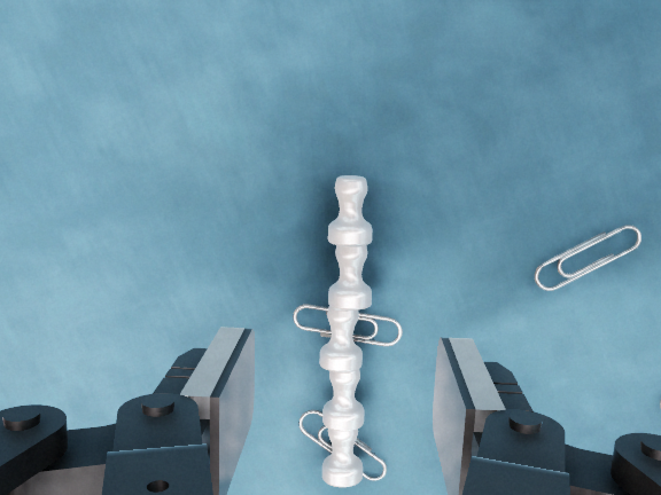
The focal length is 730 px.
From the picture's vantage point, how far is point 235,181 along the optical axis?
0.599ft

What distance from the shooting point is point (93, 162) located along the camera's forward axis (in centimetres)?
18.3

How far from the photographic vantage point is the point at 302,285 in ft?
0.62

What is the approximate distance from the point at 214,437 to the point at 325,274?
0.07 meters

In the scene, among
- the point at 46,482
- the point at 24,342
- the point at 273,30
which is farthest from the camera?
the point at 24,342

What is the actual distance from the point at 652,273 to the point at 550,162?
0.130 ft

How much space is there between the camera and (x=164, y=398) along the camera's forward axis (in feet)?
0.38

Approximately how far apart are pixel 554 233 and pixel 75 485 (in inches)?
4.95

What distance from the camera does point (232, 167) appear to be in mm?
182

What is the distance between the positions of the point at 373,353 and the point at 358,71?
0.236 ft

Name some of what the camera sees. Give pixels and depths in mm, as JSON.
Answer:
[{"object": "silver paperclip", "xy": [561, 258], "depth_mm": 183}, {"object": "white knobbly rod", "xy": [343, 425], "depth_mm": 182}]

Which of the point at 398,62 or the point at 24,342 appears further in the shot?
the point at 24,342

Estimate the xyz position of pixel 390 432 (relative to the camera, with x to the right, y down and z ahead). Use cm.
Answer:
(1.6, 5.0, 19.7)

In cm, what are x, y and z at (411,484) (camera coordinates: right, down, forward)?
(2.2, 6.5, 20.0)

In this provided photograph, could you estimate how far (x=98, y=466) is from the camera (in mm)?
107

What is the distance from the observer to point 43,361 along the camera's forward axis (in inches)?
7.70

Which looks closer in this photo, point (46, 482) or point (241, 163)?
point (46, 482)

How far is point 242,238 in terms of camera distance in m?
0.19
